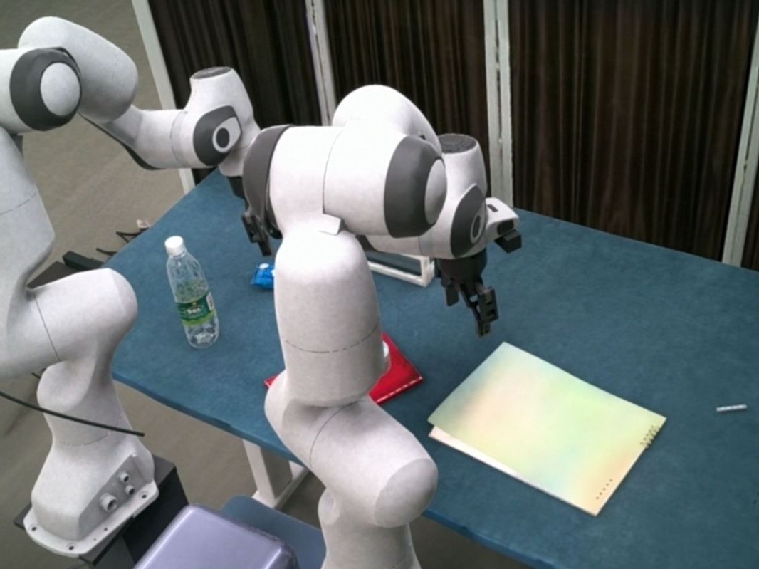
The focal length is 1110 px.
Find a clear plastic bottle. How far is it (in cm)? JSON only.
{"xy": [201, 312], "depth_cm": 192.4}
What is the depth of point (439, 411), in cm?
175.3
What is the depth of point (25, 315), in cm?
149.8
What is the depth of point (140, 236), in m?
2.261
